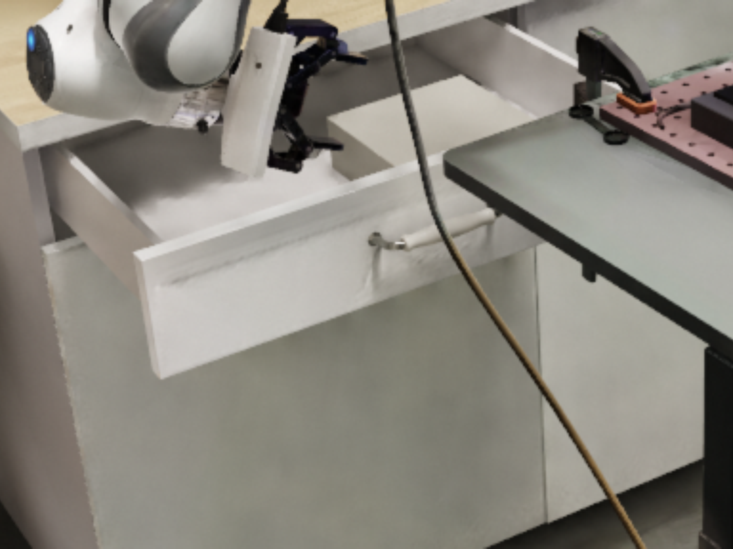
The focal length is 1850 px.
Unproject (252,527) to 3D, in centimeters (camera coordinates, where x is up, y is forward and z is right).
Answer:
(-30.5, 222.9, -13.7)

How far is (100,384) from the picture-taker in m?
2.04

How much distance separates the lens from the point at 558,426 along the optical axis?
7.911 ft

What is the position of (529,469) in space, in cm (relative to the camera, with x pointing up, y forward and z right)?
(-25.6, 242.2, 21.4)

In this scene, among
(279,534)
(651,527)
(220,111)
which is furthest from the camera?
(651,527)

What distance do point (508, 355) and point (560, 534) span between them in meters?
0.41

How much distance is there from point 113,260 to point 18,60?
284mm

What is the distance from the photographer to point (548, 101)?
2055 millimetres

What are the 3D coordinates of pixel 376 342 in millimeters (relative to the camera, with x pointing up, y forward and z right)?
(-81, 2206, 13)

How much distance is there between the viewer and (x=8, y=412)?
2.38m

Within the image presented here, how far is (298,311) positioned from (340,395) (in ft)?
1.58

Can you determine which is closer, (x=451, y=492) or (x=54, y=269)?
(x=54, y=269)

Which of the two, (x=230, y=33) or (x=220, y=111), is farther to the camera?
(x=220, y=111)

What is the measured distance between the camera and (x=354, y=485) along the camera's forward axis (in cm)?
228.2

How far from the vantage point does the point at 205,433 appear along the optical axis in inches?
84.09

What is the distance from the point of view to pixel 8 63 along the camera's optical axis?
1.98 m

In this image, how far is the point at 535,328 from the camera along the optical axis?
2.32m

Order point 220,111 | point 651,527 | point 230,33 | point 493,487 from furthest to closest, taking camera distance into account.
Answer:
point 651,527, point 493,487, point 220,111, point 230,33

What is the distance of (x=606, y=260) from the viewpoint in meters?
1.48

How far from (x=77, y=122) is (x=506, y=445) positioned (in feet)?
2.61

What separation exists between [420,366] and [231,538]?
0.31 meters

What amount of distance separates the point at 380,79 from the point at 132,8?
26.92 inches

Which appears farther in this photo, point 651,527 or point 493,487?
point 651,527
